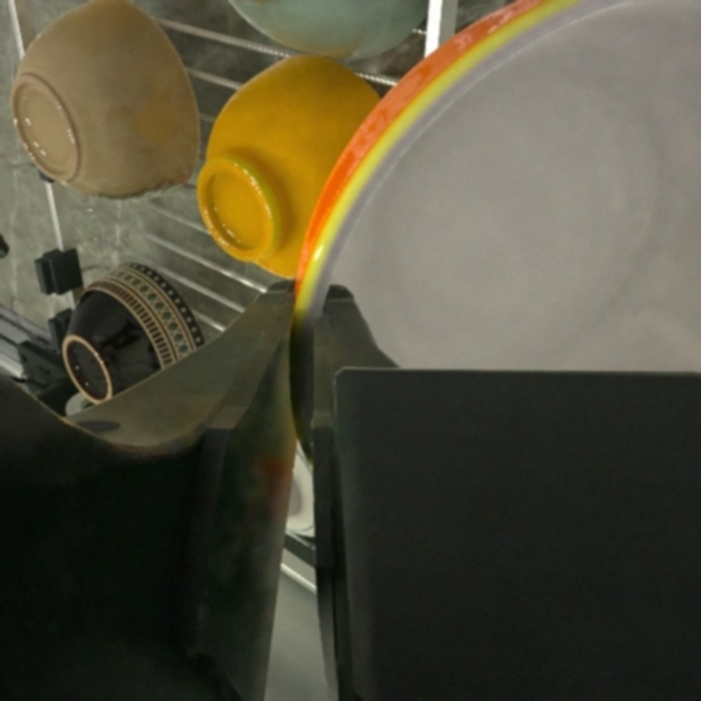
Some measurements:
How far must the arm move sideways so the gripper is aligned with the beige bowl at (x=111, y=69) (mm)?
left by 123

Is the gripper going to be short of the beige bowl at (x=111, y=69) even after moving 400 mm in the direction it points?
No.

